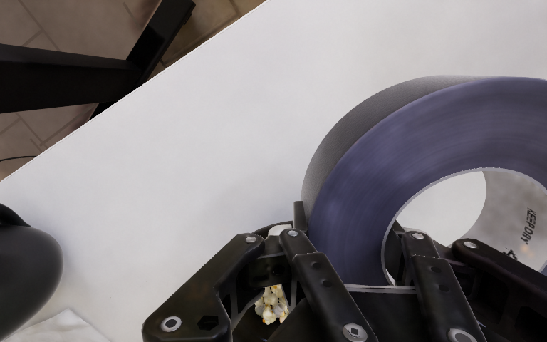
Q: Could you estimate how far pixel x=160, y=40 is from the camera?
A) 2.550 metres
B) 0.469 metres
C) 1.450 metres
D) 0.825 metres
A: D
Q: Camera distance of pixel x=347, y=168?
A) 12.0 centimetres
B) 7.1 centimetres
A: A
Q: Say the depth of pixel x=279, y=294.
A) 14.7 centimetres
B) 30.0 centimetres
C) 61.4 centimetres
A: B
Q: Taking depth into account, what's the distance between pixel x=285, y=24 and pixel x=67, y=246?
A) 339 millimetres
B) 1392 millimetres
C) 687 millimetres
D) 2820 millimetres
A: A
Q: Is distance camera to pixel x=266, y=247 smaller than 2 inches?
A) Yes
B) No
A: B
